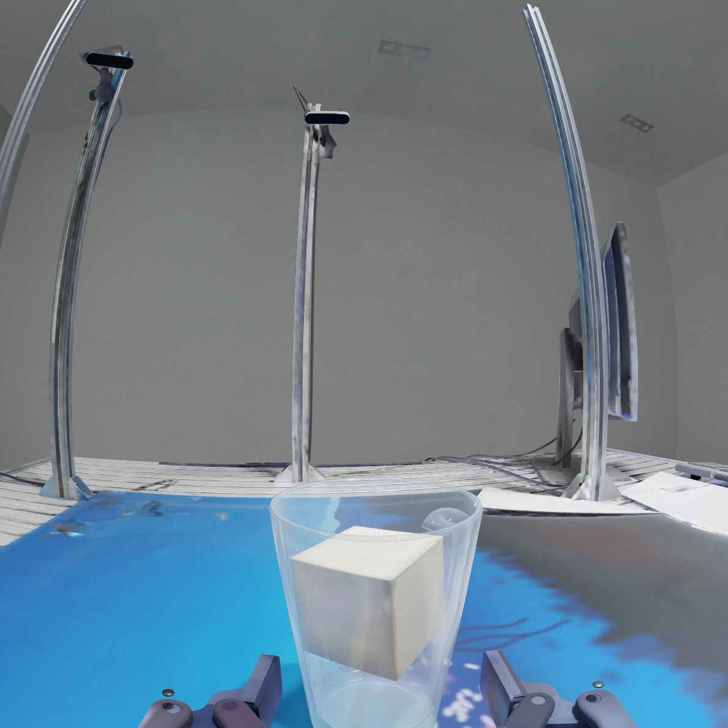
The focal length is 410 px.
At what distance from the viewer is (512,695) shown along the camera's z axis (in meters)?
0.100

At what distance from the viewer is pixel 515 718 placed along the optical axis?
0.277 feet

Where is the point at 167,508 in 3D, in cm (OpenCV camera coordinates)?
(-28.2, 20.5, 51.3)

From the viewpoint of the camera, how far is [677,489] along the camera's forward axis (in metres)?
0.530

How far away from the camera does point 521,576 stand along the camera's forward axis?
32.4cm

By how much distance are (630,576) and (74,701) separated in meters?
0.438

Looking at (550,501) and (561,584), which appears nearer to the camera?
(561,584)

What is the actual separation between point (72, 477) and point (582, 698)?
679 millimetres

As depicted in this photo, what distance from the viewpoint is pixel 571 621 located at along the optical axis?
0.236 m

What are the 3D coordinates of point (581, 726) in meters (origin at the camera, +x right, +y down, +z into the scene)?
(0.069, 0.115, 0.079)

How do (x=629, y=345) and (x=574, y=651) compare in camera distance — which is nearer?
(x=574, y=651)

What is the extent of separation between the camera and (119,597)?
0.257 m

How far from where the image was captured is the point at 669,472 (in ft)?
2.164

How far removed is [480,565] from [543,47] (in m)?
0.892

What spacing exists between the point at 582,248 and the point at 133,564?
29.22 inches

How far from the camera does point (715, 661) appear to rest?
0.138 meters

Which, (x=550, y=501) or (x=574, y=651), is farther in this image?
(x=550, y=501)
